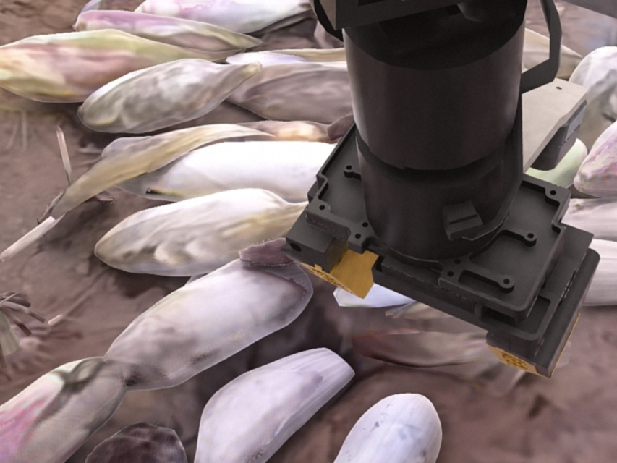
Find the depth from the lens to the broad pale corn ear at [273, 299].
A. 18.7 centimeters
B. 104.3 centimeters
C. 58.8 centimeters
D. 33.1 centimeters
C
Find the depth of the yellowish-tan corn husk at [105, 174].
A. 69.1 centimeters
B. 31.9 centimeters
A
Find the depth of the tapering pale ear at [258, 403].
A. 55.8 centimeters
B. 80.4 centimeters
A
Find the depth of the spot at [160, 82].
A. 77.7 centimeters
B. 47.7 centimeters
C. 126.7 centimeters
A
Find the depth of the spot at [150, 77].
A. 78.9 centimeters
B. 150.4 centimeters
A
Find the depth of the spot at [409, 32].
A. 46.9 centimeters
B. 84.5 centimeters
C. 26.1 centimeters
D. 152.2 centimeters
C
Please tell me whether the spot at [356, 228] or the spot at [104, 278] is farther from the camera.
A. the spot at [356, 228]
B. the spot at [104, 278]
B
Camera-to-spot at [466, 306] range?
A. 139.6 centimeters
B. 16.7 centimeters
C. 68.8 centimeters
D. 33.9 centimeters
D
